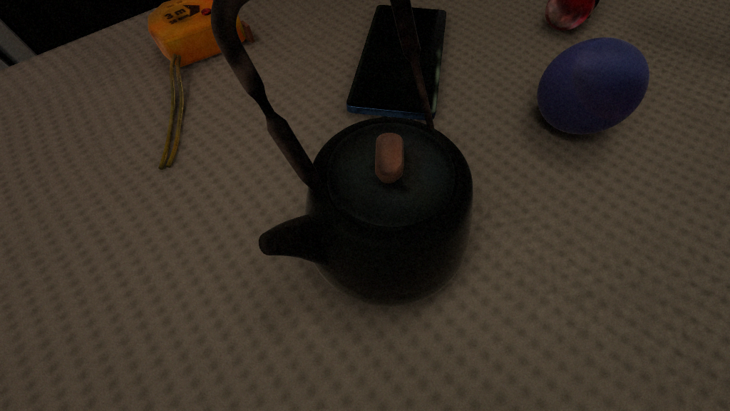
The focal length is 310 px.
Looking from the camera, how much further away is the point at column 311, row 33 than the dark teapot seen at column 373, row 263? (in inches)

The distance from the camera to the point at column 311, row 33 exceeds that to the dark teapot seen at column 373, row 263 by 7.0 inches.

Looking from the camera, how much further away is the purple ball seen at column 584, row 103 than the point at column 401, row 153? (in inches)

The distance from the camera to the purple ball seen at column 584, row 103 exceeds that to the point at column 401, row 153 by 2.8 inches.

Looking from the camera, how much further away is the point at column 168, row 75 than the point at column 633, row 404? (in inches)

The distance from the camera to the point at column 168, row 75 exceeds that to the point at column 633, row 404 by 5.4 inches.

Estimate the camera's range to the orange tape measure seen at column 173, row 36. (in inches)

Measured from the camera, the orange tape measure seen at column 173, row 36 is 10.7 inches away.

